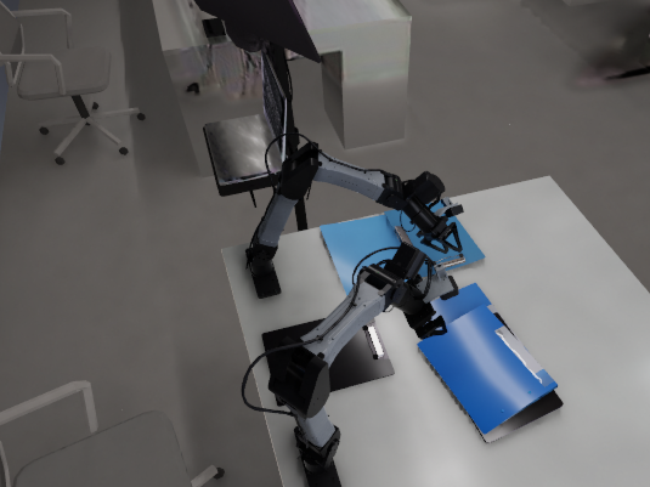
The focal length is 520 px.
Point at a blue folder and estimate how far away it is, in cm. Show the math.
Location: (486, 377)
Edges: (454, 320), (521, 410)
Size in pixels = sqrt((521 - 454)^2 + (410 - 320)^2) = 112 px
True size: about 30.3 cm
Distance from the camera = focal length * true size / size in pixels = 520 * 30.3 / 112 = 140.7 cm
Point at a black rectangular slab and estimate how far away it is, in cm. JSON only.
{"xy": [537, 407], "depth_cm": 132.0}
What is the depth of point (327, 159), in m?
1.277
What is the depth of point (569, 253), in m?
1.686
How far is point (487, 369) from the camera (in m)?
1.367
